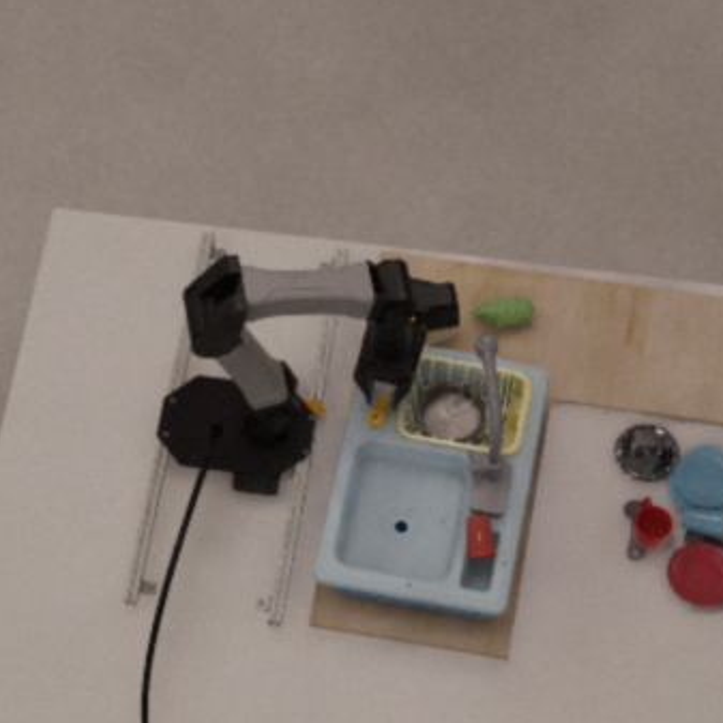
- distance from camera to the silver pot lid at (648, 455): 3.77 m
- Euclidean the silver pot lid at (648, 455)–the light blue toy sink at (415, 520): 0.37 m
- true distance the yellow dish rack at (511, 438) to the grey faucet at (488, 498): 0.14 m
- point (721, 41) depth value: 5.05 m
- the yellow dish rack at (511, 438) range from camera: 3.73 m
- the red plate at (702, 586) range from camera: 3.67 m
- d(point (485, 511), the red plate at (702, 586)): 0.34 m
